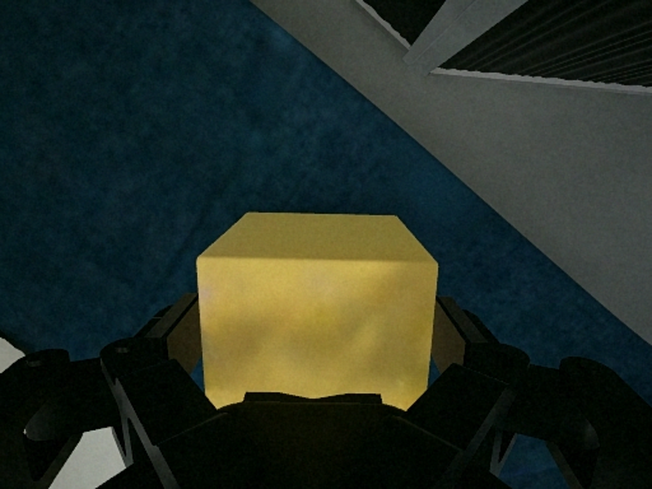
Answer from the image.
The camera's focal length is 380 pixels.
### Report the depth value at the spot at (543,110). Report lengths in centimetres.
84.0

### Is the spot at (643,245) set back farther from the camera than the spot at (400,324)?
yes

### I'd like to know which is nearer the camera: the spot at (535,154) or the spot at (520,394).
spot at (520,394)

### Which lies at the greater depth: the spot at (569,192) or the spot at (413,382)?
spot at (569,192)

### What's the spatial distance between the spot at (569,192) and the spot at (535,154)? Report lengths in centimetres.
12.8

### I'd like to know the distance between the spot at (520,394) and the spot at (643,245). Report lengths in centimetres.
109.8

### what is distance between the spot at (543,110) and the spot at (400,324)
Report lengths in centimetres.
91.9

